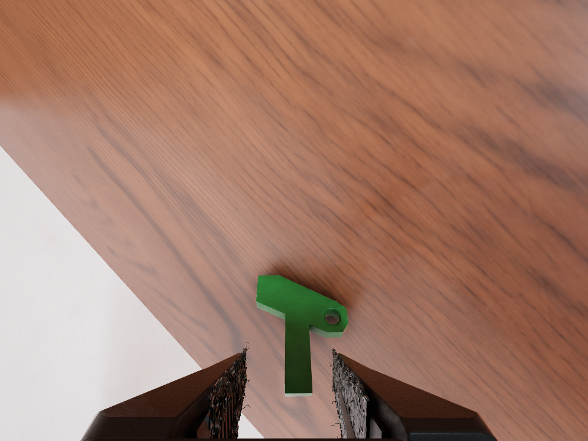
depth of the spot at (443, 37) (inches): 3.8
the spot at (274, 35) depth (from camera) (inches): 4.8
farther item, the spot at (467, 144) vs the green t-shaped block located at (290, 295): green t-shaped block located at (290, 295)
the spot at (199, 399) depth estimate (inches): 2.7
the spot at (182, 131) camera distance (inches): 6.6
